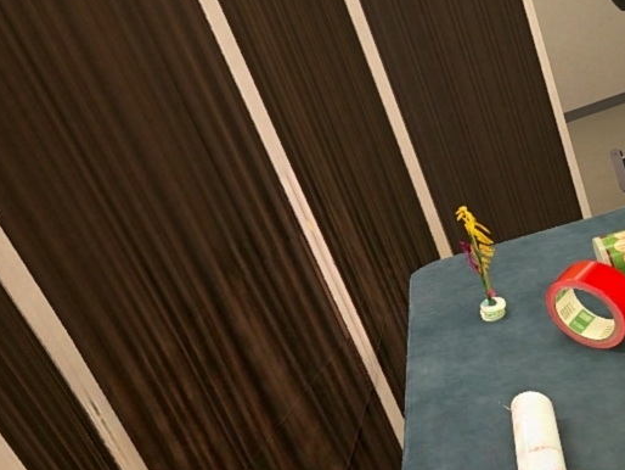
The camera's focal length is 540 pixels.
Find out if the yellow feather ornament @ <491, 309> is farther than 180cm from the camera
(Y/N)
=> N
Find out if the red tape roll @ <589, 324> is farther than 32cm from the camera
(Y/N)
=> Y
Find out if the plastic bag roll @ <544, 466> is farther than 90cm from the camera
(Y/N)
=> N
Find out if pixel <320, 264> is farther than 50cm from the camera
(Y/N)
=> Y
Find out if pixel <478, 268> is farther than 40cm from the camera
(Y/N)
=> Y
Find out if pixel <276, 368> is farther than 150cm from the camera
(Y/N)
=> N
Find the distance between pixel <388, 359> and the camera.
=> around 123.1cm
